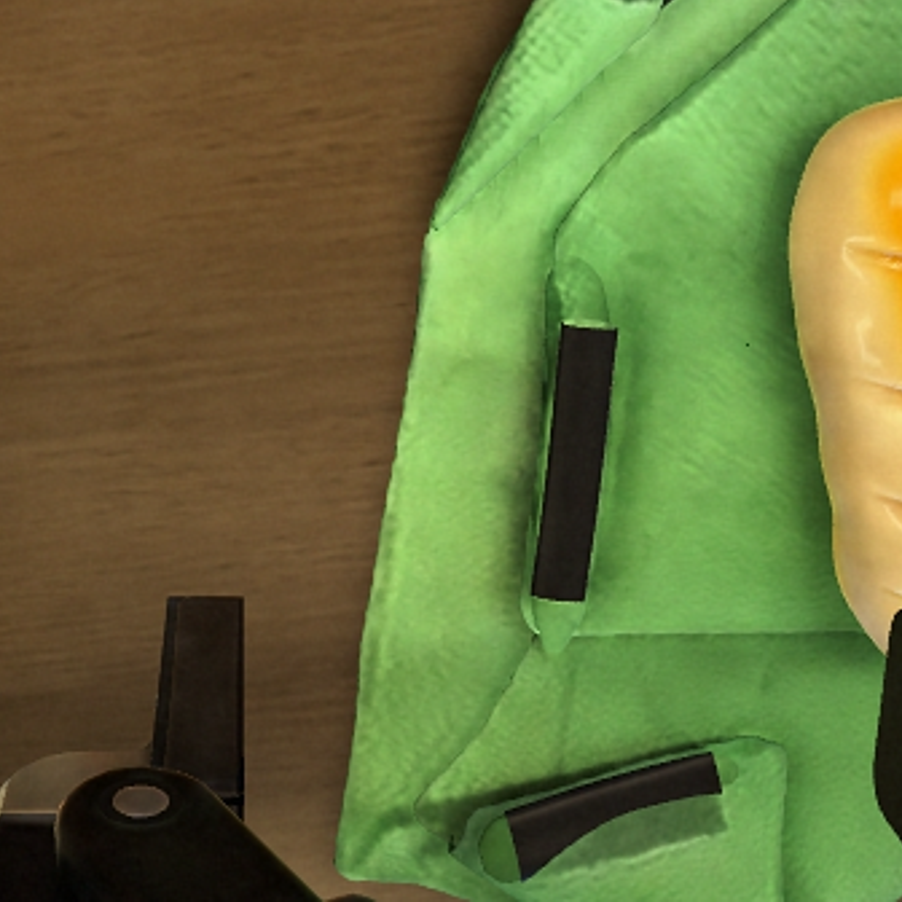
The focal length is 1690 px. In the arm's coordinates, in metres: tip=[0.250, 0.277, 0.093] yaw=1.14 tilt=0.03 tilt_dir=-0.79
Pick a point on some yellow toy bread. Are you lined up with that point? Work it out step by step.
Yellow toy bread: at (865, 226)
Going straight down, the gripper lands at: (430, 309)
Error right in the image ≈ 0.062 m
Error up in the image ≈ 0.022 m
Image right, in the arm's axes = (cos(yaw), sin(yaw)) = (cos(1.14), sin(1.14)) = (0.418, 0.909)
Image up, in the arm's axes = (-sin(yaw), cos(yaw)) = (-0.909, 0.418)
Move = error right × image right + error up × image up = 0.062 × (0.418, 0.909) + 0.022 × (-0.909, 0.418) = (0.006, 0.066) m
Goal = tip + move = (0.250, 0.277) + (0.006, 0.066) = (0.256, 0.343) m
Distance to move = √(0.006² + 0.066²) = 0.066 m
Lined up (within 0.02 m)? 0.066 ≥ 0.02, so no
